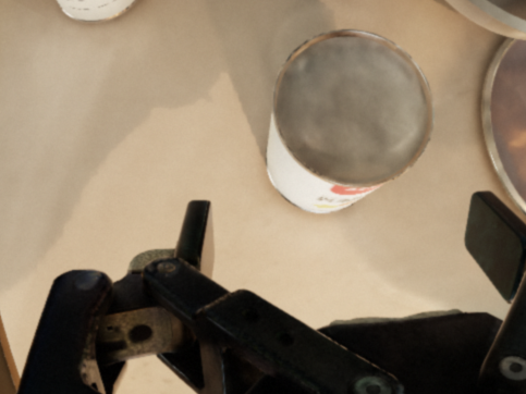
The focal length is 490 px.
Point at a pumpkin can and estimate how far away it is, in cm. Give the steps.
Location: (369, 90)
Edges: (272, 113), (432, 133)
Apparent span = √((432 − 272)² + (133 − 113)²) = 161 px
Actual span ≈ 7.4 cm
Depth = focal length × actual span ÷ apparent span = 490 × 7.4 ÷ 161 = 22.5 cm
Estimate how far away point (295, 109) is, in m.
0.22
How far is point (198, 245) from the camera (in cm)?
12.4
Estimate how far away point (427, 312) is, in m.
0.10
